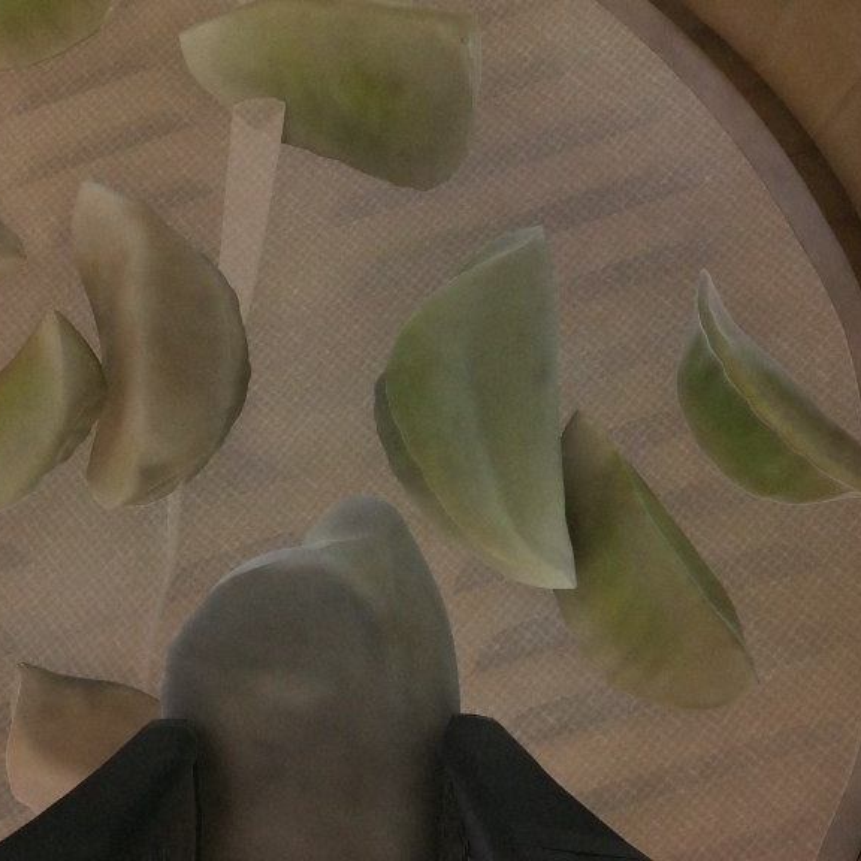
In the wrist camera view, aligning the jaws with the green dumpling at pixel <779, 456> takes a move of 0.07 m right and 0.02 m up.
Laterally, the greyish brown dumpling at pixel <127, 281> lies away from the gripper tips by 0.03 m left.
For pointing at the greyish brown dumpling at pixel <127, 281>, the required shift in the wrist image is up.
